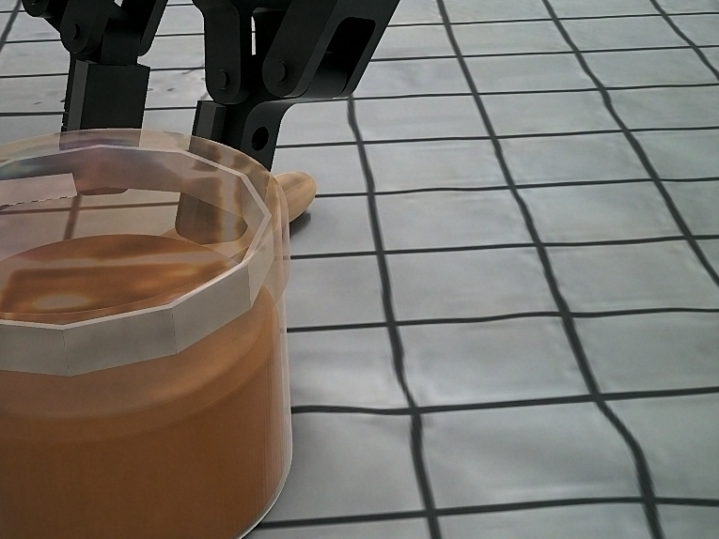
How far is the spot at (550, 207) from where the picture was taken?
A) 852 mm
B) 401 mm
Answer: B
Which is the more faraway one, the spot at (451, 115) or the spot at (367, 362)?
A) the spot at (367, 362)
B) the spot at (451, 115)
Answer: B
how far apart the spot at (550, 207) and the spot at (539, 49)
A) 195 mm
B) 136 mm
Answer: B
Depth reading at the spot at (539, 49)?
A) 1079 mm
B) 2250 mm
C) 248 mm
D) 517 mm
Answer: D
